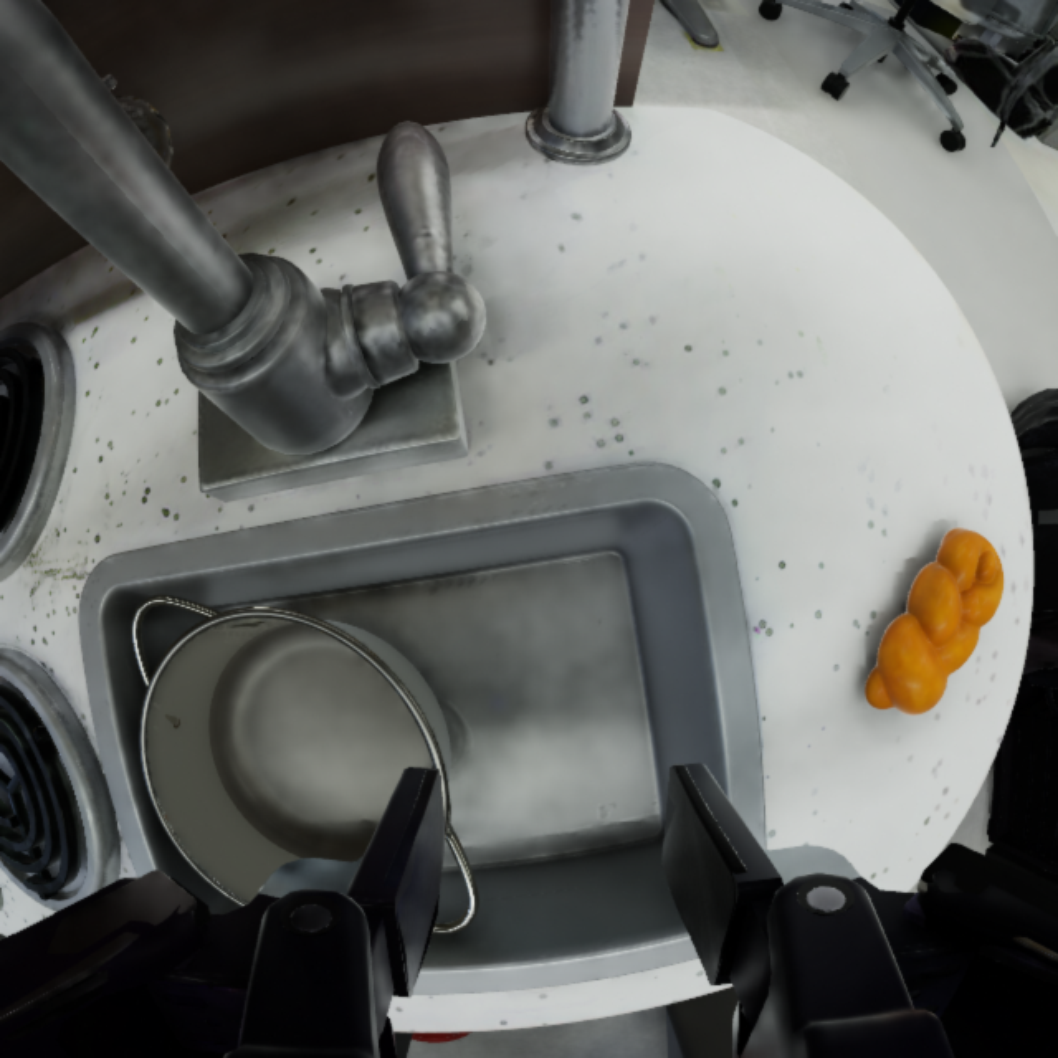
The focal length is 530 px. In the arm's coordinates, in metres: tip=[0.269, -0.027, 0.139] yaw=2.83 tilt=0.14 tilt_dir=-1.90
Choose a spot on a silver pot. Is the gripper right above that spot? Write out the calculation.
Silver pot: at (298, 713)
Where the gripper would land: (538, 684)
Gap right in the image ≈ -0.113 m
Gap up in the image ≈ -0.018 m
Image right, in the arm's axes = (cos(yaw), sin(yaw)) = (cos(2.83), sin(2.83)) = (-0.952, 0.307)
Image up, in the arm's axes = (-sin(yaw), cos(yaw)) = (-0.307, -0.952)
Move = gap right · image right + gap up · image up = -0.113 · (-0.952, 0.307) + (-0.018) · (-0.307, -0.952) = (0.113, -0.018) m
Goal = tip + move = (0.269, -0.027) + (0.113, -0.018) = (0.382, -0.045) m
Length of the move = √(0.113² + (-0.018)²) = 0.114 m
Lined up (within 0.02 m)? 0.114 ≥ 0.02, so no
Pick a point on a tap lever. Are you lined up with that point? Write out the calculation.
Tap lever: at (438, 316)
Where the gripper would land: (538, 684)
Gap right in the image ≈ -0.026 m
Gap up in the image ≈ 0.108 m
Image right, in the arm's axes = (cos(yaw), sin(yaw)) = (cos(2.83), sin(2.83)) = (-0.952, 0.307)
Image up, in the arm's axes = (-sin(yaw), cos(yaw)) = (-0.307, -0.952)
Move = gap right · image right + gap up · image up = -0.026 · (-0.952, 0.307) + 0.108 · (-0.307, -0.952) = (-0.008, -0.111) m
Goal = tip + move = (0.269, -0.027) + (-0.008, -0.111) = (0.261, -0.138) m
Length of the move = √((-0.008)² + (-0.111)²) = 0.111 m
Lined up (within 0.02 m)? 0.111 ≥ 0.02, so no
